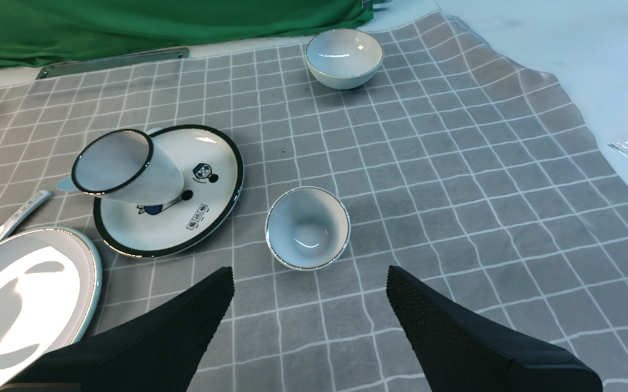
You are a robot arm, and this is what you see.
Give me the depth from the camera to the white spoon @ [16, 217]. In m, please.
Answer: 0.240 meters
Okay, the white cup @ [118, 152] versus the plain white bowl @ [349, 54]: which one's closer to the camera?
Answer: The white cup
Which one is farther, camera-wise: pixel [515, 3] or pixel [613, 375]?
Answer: Pixel [515, 3]
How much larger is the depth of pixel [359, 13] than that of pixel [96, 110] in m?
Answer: 0.060 meters
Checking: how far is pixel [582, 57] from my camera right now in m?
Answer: 0.335 meters
